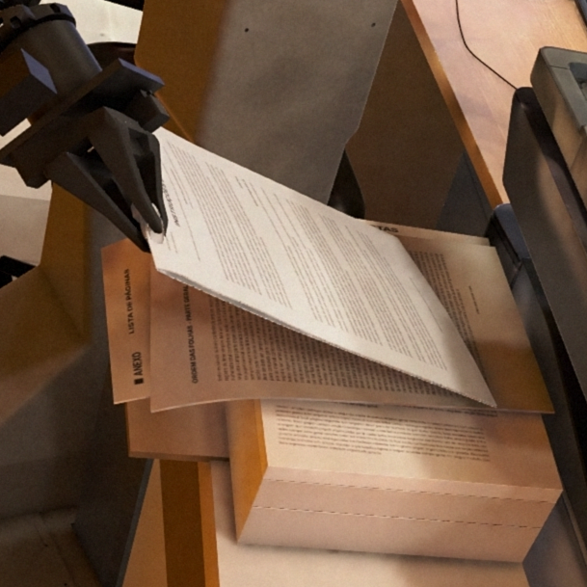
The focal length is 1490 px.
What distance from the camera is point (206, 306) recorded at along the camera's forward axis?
111.8cm

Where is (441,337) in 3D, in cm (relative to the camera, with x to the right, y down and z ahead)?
(10.9, 3.2, 109.0)

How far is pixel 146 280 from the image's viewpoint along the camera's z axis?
1158mm

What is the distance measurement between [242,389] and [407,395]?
0.123 m

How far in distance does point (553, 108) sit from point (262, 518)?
1.157ft

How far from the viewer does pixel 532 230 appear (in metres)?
1.072

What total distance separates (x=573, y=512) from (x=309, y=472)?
0.665ft

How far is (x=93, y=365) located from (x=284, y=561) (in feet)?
2.748

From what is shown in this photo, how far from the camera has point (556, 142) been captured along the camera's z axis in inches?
42.48

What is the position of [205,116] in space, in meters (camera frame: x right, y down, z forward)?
(-0.081, -0.164, 1.384)

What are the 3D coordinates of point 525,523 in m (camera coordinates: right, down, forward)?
(0.167, 0.166, 1.069)

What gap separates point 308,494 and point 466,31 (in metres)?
1.221

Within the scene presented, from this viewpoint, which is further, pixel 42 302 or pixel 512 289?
pixel 42 302

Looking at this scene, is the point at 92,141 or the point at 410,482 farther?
the point at 410,482

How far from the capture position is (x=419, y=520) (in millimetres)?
1053

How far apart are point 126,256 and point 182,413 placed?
141 millimetres

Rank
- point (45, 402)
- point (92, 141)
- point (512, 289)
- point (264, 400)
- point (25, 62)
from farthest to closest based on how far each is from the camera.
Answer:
point (45, 402)
point (512, 289)
point (264, 400)
point (92, 141)
point (25, 62)

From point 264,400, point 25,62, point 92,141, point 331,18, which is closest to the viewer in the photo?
point 25,62

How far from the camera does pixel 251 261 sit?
987 mm

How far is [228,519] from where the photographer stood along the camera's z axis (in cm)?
106.6

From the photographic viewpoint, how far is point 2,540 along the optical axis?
186.1cm

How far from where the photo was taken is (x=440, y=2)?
7.089 feet

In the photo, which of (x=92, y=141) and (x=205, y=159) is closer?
(x=92, y=141)
